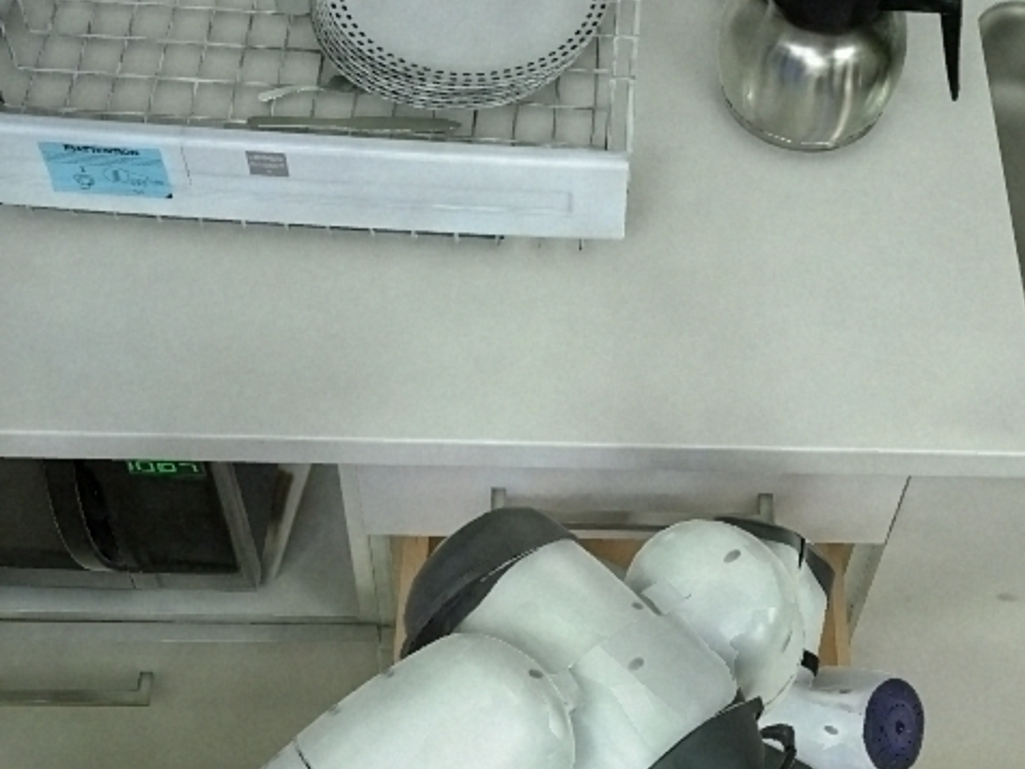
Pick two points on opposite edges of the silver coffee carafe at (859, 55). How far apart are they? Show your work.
Physical span: about 21.4 cm
Edge pixels: (719, 28), (960, 75)
Apparent span = sqrt((960 - 719)^2 + (75 - 28)^2) = 246 px
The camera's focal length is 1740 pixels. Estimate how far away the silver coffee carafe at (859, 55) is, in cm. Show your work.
Depth = focal length * physical span / apparent span = 1740 * 21.4 / 246 = 151.4 cm
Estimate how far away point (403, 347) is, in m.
1.393
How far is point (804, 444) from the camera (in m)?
1.371
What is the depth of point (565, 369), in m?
1.394
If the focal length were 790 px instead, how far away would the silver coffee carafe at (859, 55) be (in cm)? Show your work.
Depth = focal length * physical span / apparent span = 790 * 21.4 / 246 = 68.7 cm
